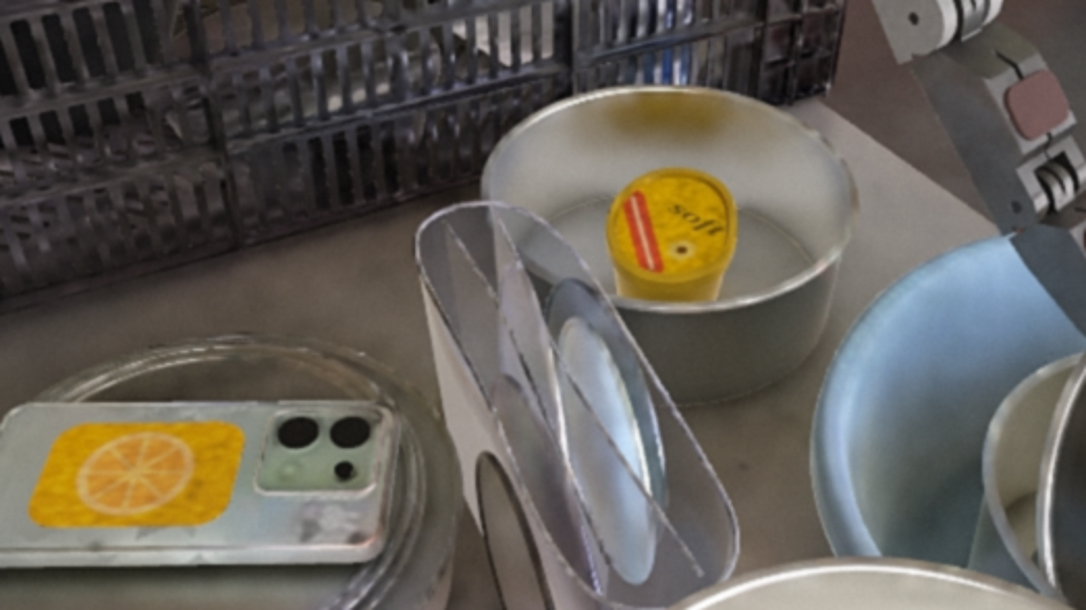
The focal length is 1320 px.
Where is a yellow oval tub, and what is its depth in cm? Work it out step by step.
Position in the image: (671, 216)
Opposite edges: (606, 235), (737, 235)
Size in pixels = 737 - 606 = 131 px
Real size ≈ 6.8 cm
Distance = focal length * real size / size in pixels = 1320 * 6.8 / 131 = 68.5 cm
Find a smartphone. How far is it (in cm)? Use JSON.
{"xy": [229, 505], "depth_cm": 50.9}
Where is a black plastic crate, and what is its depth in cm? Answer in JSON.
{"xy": [775, 50], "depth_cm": 84.8}
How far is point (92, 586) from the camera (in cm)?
49.5
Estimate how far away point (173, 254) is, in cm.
71.8
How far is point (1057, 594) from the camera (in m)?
0.47
